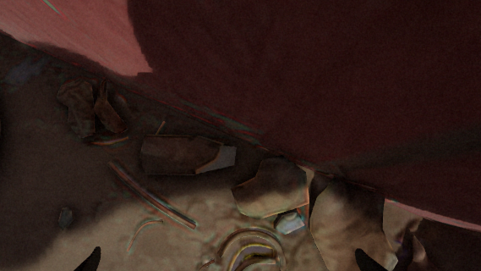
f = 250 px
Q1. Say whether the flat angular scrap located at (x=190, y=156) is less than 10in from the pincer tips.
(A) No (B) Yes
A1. B

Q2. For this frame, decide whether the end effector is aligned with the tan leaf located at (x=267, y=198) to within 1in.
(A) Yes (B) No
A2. B

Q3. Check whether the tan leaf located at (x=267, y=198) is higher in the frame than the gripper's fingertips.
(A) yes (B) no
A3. A

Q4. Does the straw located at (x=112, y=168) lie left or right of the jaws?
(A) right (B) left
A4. B

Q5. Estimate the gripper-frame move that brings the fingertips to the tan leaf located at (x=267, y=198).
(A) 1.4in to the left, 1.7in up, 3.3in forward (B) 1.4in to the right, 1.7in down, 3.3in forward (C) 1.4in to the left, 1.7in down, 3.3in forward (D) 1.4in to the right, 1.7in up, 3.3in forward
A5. B

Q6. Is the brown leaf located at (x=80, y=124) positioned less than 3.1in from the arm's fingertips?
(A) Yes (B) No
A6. B

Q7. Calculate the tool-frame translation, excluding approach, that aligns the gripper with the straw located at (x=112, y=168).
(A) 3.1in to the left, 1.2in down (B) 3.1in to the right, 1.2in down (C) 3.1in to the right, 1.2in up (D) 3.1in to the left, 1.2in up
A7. A

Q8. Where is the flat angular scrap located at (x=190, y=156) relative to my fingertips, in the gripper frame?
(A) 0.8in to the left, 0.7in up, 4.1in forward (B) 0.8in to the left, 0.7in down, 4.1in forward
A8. B

